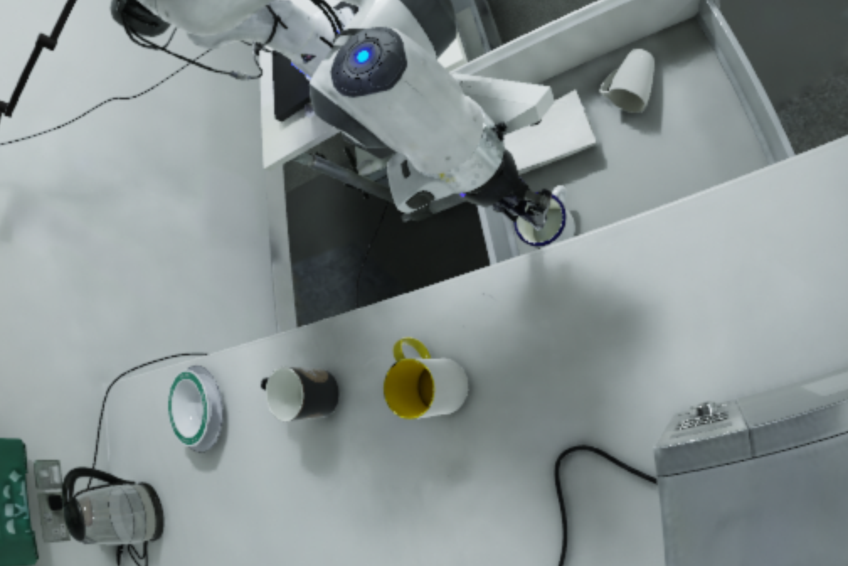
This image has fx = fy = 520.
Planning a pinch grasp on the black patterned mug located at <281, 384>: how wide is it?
~8.3 centimeters

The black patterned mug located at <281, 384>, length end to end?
~12.5 centimeters

